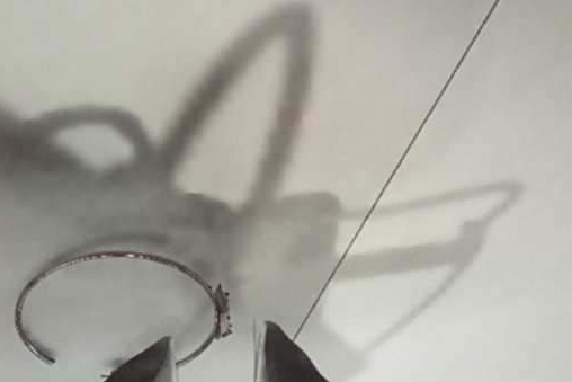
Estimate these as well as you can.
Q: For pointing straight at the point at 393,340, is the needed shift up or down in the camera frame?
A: down
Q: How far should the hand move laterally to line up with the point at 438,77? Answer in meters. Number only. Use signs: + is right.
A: +0.052
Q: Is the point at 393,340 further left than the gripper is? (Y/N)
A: N.
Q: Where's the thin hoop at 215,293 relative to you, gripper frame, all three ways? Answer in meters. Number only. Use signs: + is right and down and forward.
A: [-0.001, -0.007, +0.006]
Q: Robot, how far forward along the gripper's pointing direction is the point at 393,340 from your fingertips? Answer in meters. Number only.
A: 0.037
